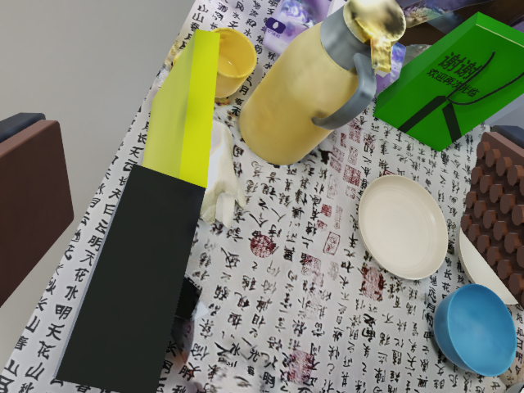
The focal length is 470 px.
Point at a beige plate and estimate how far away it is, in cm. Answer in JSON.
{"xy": [384, 219], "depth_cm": 85.1}
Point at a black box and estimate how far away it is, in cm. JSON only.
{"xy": [151, 259], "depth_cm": 44.6}
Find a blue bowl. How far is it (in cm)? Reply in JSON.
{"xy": [472, 322], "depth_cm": 84.2}
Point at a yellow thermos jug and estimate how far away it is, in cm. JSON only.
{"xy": [325, 61], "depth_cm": 60.2}
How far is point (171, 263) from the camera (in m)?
0.45
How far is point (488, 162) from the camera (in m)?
0.08
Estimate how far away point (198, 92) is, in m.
0.56
